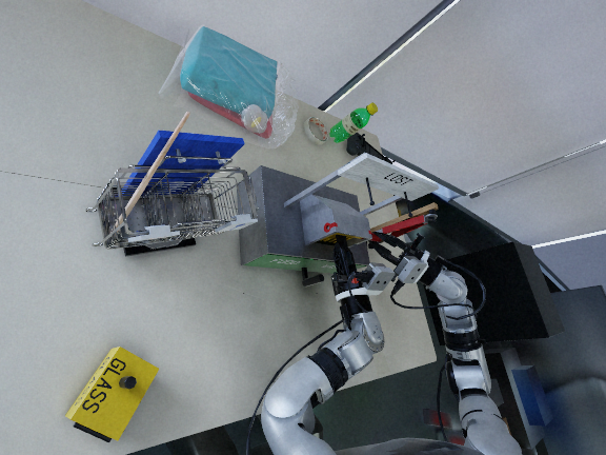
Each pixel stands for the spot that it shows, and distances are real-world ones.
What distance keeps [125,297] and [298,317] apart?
1.169 ft

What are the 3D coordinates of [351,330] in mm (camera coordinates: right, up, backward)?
(84, -180, -579)

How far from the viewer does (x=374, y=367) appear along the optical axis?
0.82 m

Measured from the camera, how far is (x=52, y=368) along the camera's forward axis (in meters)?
0.41

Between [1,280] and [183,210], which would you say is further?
[183,210]

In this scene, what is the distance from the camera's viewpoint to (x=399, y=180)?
59.2 cm

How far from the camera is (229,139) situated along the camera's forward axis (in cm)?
44.8

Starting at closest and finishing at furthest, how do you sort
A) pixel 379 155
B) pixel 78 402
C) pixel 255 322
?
pixel 78 402
pixel 255 322
pixel 379 155

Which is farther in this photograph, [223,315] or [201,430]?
[223,315]

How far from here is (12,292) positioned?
40.6cm

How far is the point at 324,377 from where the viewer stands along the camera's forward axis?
485 millimetres

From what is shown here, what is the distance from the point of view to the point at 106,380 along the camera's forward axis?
40.3 cm

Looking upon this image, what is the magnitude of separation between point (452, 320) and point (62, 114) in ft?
2.63

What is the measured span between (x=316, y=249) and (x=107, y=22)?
629mm

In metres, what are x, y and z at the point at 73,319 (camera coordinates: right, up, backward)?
(-0.327, -0.131, -0.441)

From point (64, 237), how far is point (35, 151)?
0.14m

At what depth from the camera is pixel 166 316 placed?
52.9 cm
